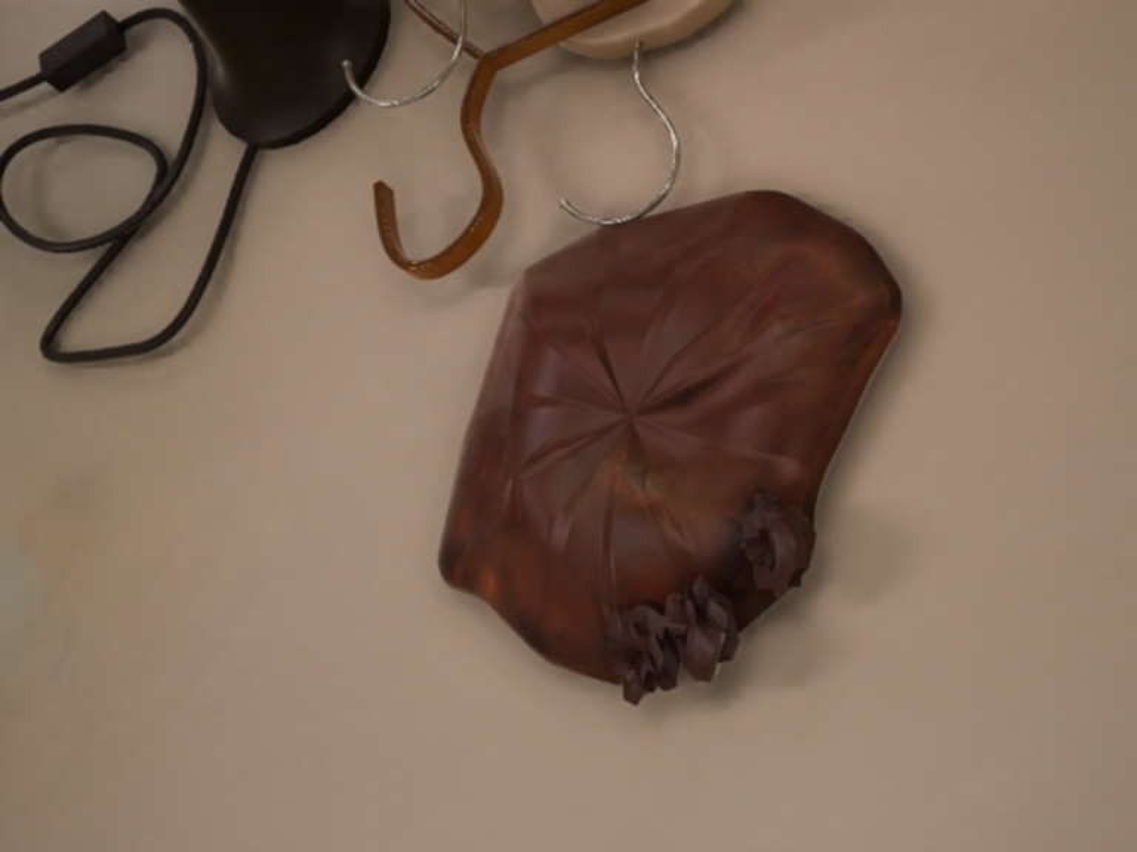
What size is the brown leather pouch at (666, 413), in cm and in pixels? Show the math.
True span ≈ 16.6 cm
Opposite edges: (572, 672), (747, 191)
Span in pixels = √((747 - 572)² + (672 - 191)²) = 512 px
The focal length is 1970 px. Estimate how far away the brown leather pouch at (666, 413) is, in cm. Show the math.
Distance = focal length × true span / span in pixels = 1970 × 16.6 / 512 = 63.9 cm
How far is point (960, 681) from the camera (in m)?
0.55
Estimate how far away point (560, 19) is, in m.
0.71
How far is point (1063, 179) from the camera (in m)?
0.60
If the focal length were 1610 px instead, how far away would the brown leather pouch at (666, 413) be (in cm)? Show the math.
Distance = focal length × true span / span in pixels = 1610 × 16.6 / 512 = 52.2 cm
